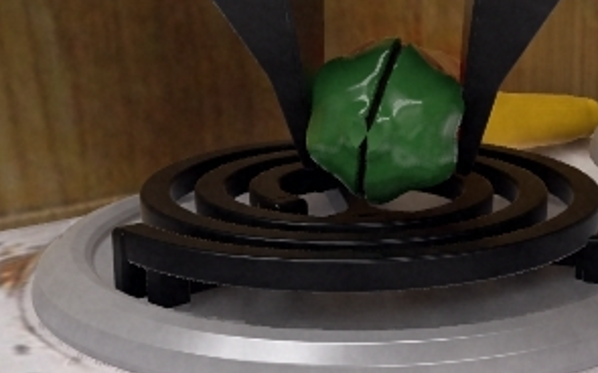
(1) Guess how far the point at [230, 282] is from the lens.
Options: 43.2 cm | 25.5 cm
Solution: 25.5 cm
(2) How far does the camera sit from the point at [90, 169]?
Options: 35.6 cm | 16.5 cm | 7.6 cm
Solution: 35.6 cm
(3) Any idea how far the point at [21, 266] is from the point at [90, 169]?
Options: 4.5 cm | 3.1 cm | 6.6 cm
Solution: 4.5 cm
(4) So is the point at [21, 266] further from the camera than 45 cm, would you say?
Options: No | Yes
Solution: No
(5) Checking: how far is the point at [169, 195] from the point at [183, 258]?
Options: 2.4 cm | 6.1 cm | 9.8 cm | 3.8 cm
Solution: 3.8 cm
